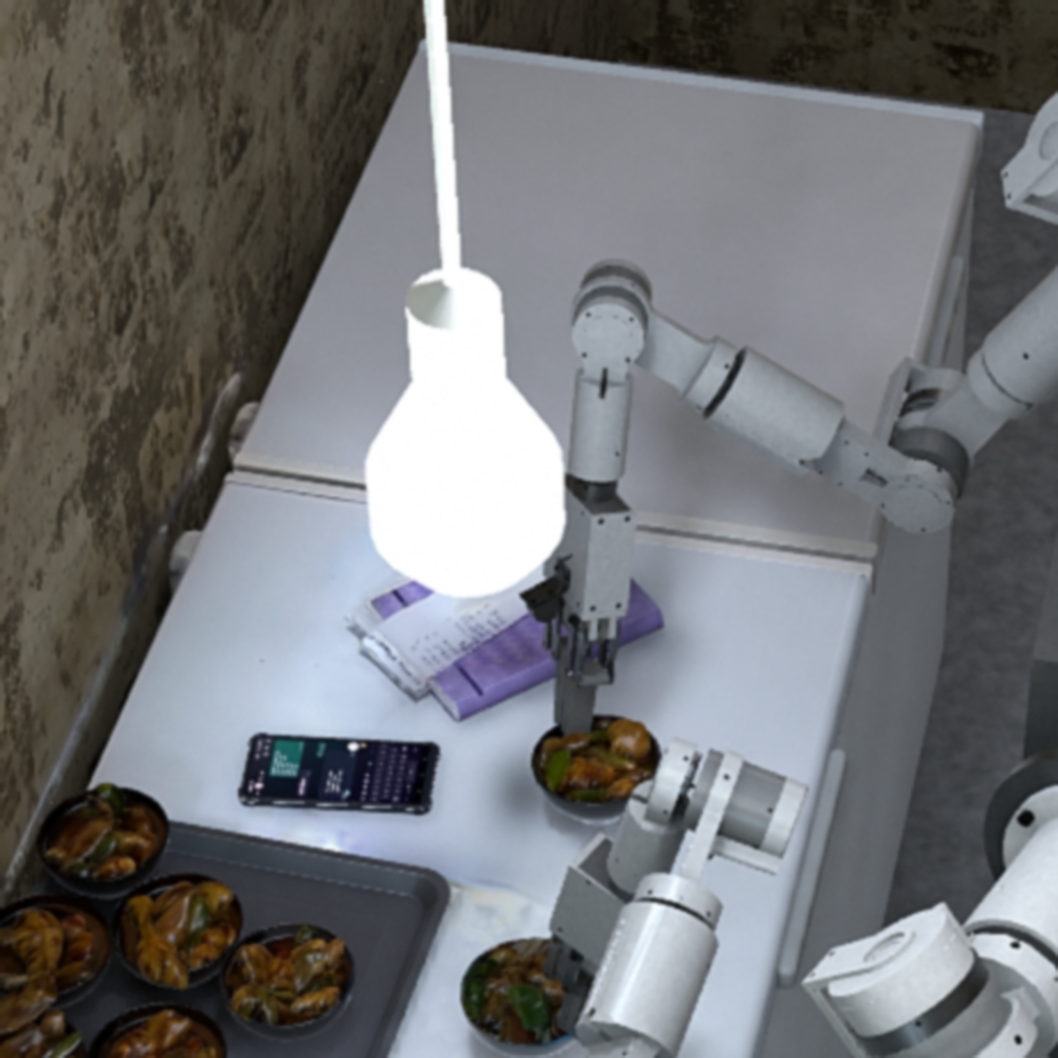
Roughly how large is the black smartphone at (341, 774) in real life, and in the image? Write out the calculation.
True size ≈ 16.1 cm
Edges: (245, 769), (434, 779)
Apparent size = √((434 − 245)² + (779 − 769)²) = 189 px
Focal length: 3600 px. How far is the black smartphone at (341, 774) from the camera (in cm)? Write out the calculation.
Distance from the camera = focal length × true size / apparent size = 3600 × 16.1 / 189 = 306.7 cm
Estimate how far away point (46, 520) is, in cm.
305.3
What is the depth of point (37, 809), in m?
3.136
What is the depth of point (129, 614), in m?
3.311
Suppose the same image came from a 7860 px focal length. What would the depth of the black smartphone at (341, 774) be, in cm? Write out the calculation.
Distance from the camera = focal length × true size / apparent size = 7860 × 16.1 / 189 = 669.6 cm
